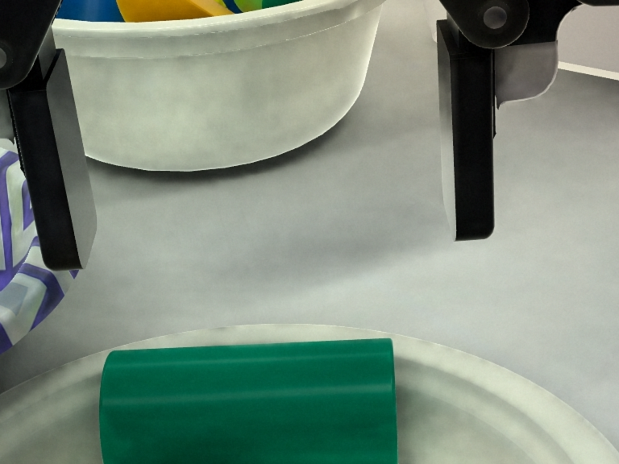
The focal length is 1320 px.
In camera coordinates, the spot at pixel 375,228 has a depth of 15.2 in.
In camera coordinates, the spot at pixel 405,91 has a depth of 18.9 in.
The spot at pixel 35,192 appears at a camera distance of 9.4 in.
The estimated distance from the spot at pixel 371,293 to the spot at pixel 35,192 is 5.3 in.
